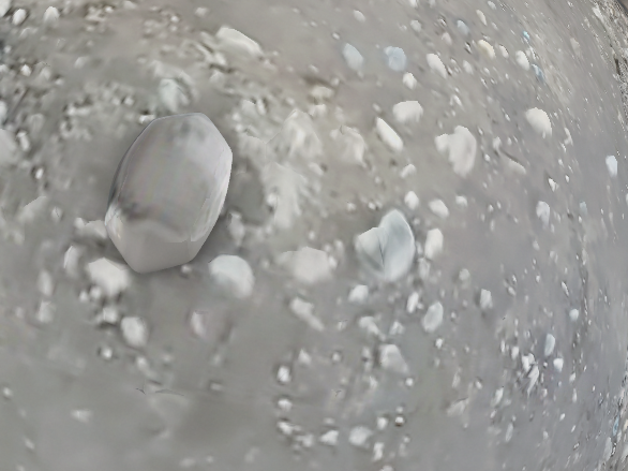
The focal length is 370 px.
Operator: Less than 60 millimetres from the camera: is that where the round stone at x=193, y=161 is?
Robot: No.
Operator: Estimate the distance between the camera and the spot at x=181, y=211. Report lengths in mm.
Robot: 134
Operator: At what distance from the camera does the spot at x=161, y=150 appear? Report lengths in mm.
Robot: 132
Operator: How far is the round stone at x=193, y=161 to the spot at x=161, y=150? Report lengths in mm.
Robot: 14
